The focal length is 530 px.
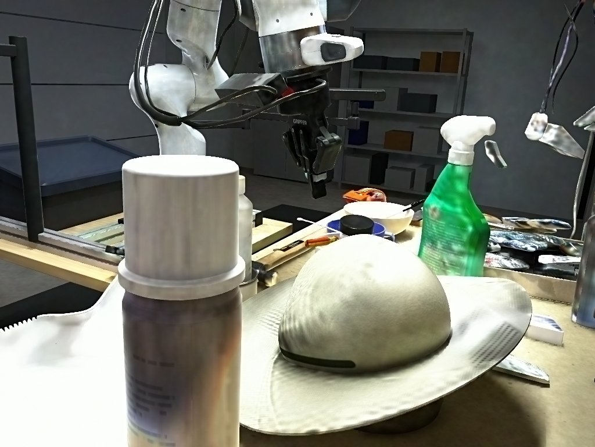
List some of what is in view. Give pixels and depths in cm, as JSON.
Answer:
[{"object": "sun hat", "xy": [328, 333], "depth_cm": 46.7}]

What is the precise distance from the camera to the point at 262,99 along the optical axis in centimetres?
60.7

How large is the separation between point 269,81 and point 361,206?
0.591 metres

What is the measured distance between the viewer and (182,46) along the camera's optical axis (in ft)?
3.887

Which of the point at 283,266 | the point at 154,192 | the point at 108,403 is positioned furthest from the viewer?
the point at 283,266

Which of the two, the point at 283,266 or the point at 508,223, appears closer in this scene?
the point at 283,266

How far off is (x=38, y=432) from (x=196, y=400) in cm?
25.6

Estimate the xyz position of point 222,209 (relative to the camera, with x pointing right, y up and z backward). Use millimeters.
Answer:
(-39, 7, -275)

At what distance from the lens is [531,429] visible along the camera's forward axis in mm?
499

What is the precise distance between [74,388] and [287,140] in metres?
0.430

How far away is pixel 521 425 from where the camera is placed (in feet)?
1.658

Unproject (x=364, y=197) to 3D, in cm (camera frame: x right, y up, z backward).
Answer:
(15.1, 5.8, -120.2)

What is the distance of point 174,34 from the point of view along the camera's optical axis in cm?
116.7

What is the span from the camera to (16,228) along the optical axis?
4.167 ft

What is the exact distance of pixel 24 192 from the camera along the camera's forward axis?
3.974 feet

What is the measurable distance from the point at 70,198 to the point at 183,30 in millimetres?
532

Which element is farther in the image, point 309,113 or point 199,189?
point 309,113

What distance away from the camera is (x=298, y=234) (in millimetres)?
1083
